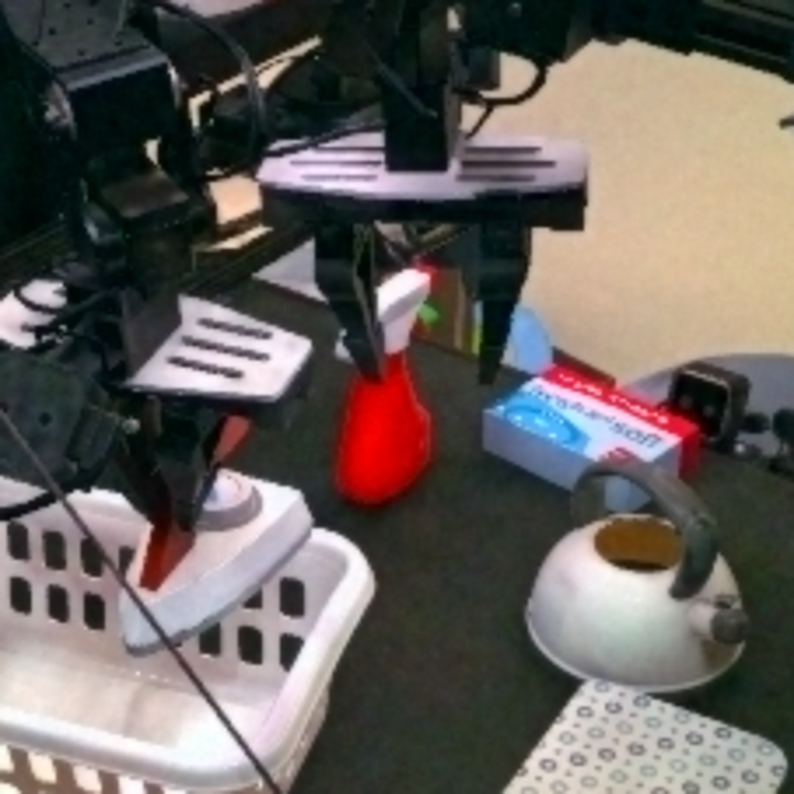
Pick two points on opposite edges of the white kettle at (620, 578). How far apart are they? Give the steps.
Actual span ≈ 12.7 cm
Endpoints: (549, 550), (751, 631)
Span in pixels = √((751 − 549)² + (631 − 550)²) = 218 px
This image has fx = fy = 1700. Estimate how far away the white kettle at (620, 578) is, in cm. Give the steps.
Distance = focal length × actual span ÷ span in pixels = 1700 × 12.7 ÷ 218 = 99.0 cm
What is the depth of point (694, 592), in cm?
94.3
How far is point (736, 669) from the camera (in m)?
0.984
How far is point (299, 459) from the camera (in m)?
1.203
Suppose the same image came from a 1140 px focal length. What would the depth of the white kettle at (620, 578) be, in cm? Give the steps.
Distance = focal length × actual span ÷ span in pixels = 1140 × 12.7 ÷ 218 = 66.4 cm
